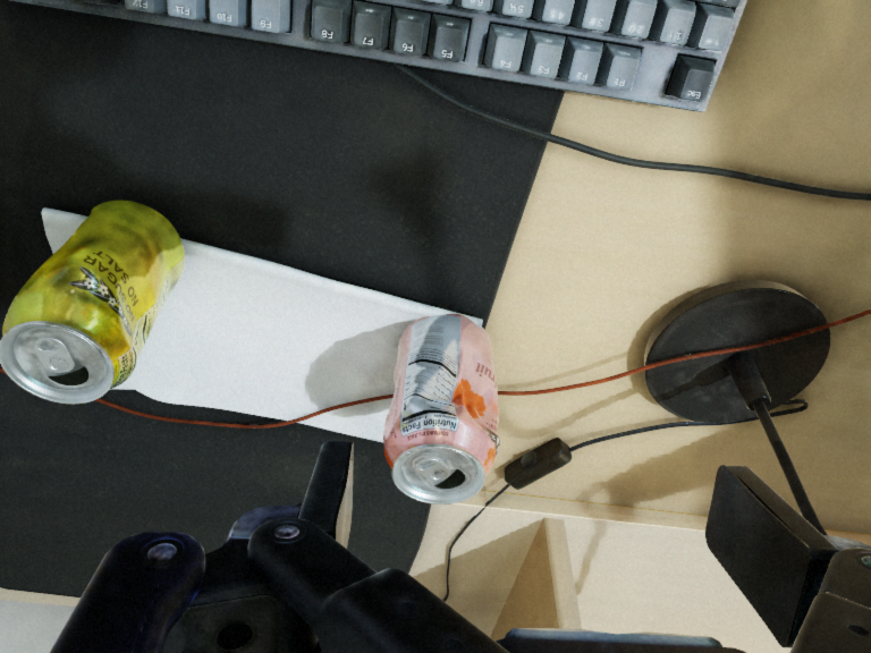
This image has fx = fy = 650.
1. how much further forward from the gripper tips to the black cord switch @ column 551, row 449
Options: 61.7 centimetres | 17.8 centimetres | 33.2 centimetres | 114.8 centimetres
33.2 centimetres
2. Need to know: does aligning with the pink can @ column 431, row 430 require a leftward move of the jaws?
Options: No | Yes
Yes
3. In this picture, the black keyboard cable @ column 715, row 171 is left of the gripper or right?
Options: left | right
right
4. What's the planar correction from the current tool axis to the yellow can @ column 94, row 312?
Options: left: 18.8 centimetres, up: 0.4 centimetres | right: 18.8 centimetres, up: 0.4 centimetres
left: 18.8 centimetres, up: 0.4 centimetres
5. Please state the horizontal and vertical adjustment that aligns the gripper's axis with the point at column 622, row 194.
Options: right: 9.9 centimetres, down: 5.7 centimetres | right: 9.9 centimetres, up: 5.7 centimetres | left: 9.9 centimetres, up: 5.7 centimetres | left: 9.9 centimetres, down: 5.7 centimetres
right: 9.9 centimetres, up: 5.7 centimetres
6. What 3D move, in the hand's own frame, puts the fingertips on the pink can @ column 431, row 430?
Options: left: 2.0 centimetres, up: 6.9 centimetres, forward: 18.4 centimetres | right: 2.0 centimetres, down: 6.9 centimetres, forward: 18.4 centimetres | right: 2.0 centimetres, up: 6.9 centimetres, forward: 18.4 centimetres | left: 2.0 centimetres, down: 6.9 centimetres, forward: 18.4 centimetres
left: 2.0 centimetres, down: 6.9 centimetres, forward: 18.4 centimetres
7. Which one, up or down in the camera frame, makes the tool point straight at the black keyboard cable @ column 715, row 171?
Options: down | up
up
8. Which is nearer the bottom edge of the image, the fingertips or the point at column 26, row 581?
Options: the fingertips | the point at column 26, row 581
the point at column 26, row 581
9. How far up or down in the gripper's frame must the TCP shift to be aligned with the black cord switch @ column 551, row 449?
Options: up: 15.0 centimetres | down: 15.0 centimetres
down: 15.0 centimetres
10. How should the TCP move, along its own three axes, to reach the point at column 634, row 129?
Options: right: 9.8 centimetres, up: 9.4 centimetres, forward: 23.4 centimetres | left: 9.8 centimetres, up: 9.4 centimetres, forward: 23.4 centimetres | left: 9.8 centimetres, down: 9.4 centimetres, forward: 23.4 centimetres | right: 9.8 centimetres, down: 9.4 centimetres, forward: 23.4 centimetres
right: 9.8 centimetres, up: 9.4 centimetres, forward: 23.4 centimetres
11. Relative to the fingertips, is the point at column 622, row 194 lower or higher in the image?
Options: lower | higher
higher
